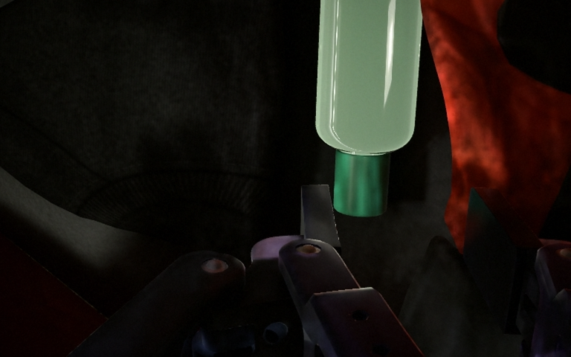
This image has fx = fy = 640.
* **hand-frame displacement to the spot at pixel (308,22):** 0.019m left, then 0.038m up, then 0.116m forward
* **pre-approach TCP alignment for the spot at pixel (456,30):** 0.024m right, then 0.045m up
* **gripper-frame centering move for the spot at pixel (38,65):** 0.134m left, then 0.021m up
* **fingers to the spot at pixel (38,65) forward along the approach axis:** 0.112m
